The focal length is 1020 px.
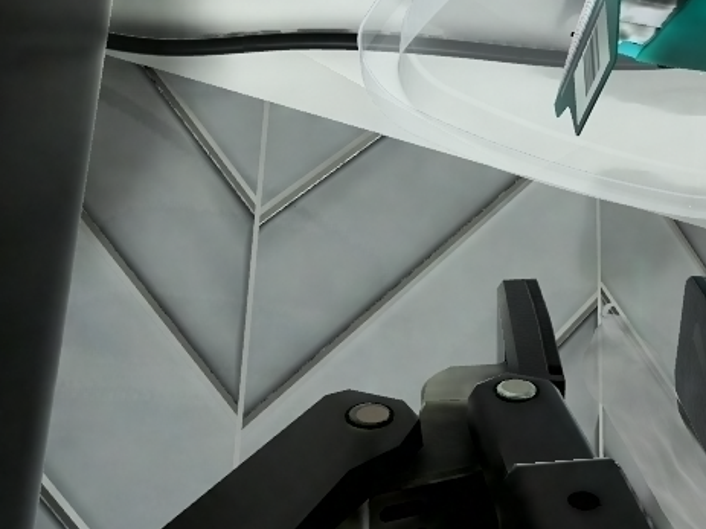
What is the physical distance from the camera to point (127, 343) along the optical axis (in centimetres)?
30.9

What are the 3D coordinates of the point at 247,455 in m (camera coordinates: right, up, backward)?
(-0.033, -0.059, -0.319)

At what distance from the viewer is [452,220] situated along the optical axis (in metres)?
0.378

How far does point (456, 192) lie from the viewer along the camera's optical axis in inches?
15.05

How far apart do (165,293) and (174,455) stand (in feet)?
0.162

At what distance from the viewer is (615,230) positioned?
417 millimetres

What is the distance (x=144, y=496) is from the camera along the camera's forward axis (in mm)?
301

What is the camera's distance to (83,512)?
29.2 cm

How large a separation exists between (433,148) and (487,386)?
0.864ft

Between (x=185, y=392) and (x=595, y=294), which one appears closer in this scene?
(x=185, y=392)

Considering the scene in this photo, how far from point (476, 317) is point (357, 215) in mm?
59

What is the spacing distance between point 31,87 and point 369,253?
203 mm

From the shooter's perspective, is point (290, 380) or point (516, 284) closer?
point (516, 284)

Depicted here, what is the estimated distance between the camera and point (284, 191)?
347 mm

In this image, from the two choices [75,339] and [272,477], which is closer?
[272,477]

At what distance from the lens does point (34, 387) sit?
6.60 inches

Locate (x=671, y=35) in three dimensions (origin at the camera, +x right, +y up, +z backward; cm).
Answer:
(8.1, 5.9, -25.6)
